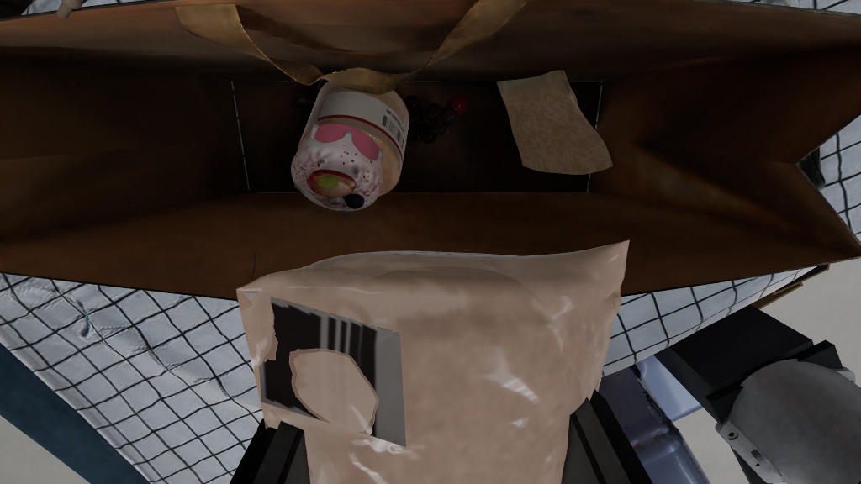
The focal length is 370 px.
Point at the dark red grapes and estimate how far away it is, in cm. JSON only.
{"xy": [428, 128], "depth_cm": 35.9}
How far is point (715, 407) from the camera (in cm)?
51.8
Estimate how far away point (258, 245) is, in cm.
21.2
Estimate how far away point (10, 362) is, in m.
0.502
